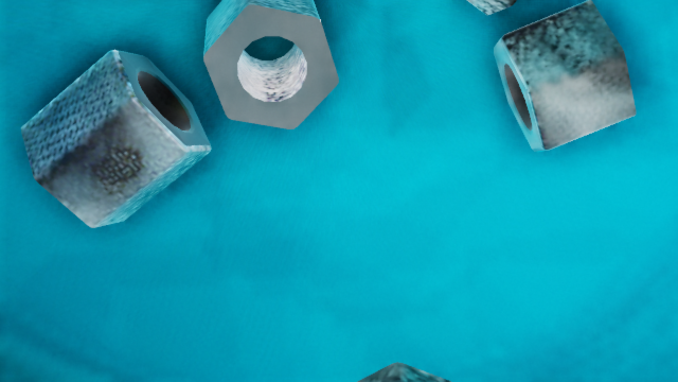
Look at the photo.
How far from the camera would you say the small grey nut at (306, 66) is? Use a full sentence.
From where the picture was taken, the small grey nut at (306, 66) is about 109 mm away.

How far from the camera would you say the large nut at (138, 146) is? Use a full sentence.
From where the picture was taken, the large nut at (138, 146) is about 112 mm away.

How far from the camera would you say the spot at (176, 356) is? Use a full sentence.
From where the picture was taken, the spot at (176, 356) is about 155 mm away.

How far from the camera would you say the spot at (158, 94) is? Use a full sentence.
From where the picture was taken, the spot at (158, 94) is about 124 mm away.

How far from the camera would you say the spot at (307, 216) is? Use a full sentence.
From where the picture was taken, the spot at (307, 216) is about 143 mm away.

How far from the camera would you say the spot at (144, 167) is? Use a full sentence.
From where the picture was taken, the spot at (144, 167) is about 113 mm away.

